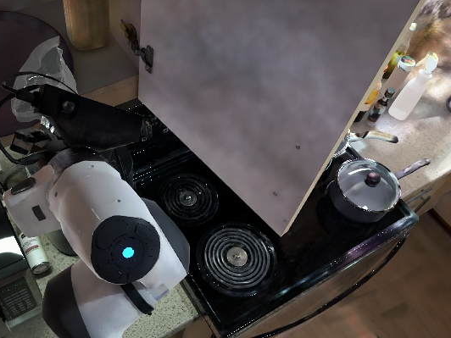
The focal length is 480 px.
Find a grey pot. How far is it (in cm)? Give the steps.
Pixel: (356, 213)
Edges: (329, 190), (375, 220)
Size in pixels = sqrt((375 - 329)^2 + (220 - 190)^2) = 55 px
Physical size: about 16.1 cm
Distance = focal length * physical size / size in pixels = 480 * 16.1 / 55 = 140.5 cm
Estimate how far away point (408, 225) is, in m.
1.505
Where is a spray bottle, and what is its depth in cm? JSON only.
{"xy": [406, 102], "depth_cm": 176.3}
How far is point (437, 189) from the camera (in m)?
2.108
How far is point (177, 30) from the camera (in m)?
0.769
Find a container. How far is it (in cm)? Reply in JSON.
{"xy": [398, 74], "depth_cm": 179.5}
